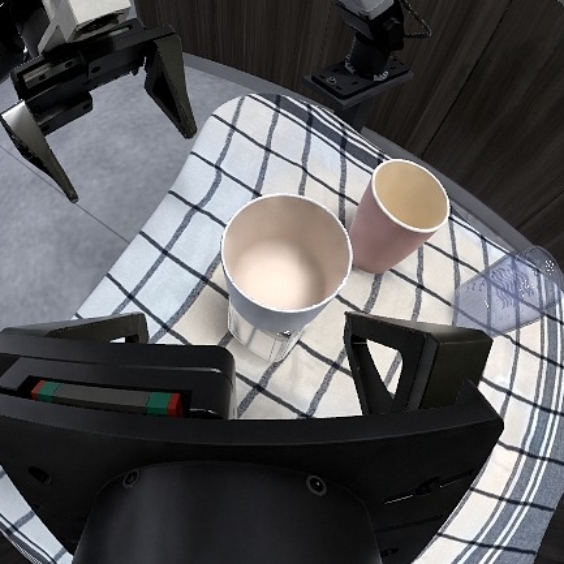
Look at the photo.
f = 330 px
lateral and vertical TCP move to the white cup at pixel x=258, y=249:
Right: 1 cm; up: 1 cm
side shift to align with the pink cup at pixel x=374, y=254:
Right: 11 cm
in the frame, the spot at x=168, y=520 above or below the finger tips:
Below
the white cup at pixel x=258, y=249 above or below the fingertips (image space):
Above
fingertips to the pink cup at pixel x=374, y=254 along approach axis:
15 cm
